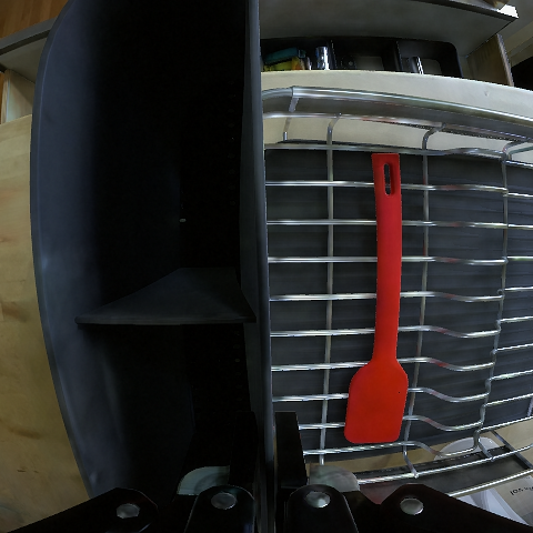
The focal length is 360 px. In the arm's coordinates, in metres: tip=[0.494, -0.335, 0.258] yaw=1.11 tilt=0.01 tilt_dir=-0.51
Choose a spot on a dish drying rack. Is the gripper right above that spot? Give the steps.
Dish drying rack: at (337, 104)
Going straight down, the gripper lands at: (262, 303)
Gap right in the image ≈ 0.052 m
Gap up in the image ≈ 0.154 m
Image right, in the arm's axes = (cos(yaw), sin(yaw)) = (cos(1.11), sin(1.11)) = (0.445, 0.896)
Image up, in the arm's axes = (-sin(yaw), cos(yaw)) = (-0.896, 0.445)
Move = gap right × image right + gap up × image up = 0.052 × (0.445, 0.896) + 0.154 × (-0.896, 0.445) = (-0.115, 0.115) m
New position = tip + move = (0.494, -0.335) + (-0.115, 0.115) = (0.379, -0.220) m
Distance to move = √((-0.115)² + 0.115²) = 0.163 m
Lined up (within 0.02 m)? 0.163 ≥ 0.02, so no
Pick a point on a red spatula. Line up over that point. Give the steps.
Red spatula: at (383, 400)
Going straight down, the gripper lands at: (262, 303)
Gap right in the image ≈ 0.107 m
Gap up in the image ≈ -0.083 m
Image right, in the arm's axes = (cos(yaw), sin(yaw)) = (cos(1.11), sin(1.11)) = (0.445, 0.896)
Image up, in the arm's axes = (-sin(yaw), cos(yaw)) = (-0.896, 0.445)
Move = gap right × image right + gap up × image up = 0.107 × (0.445, 0.896) + (-0.083) × (-0.896, 0.445) = (0.122, 0.059) m
New position = tip + move = (0.494, -0.335) + (0.122, 0.059) = (0.616, -0.276) m
Distance to move = √(0.122² + 0.059²) = 0.136 m
Lined up before the move (within 0.02 m)? 0.136 ≥ 0.02, so no
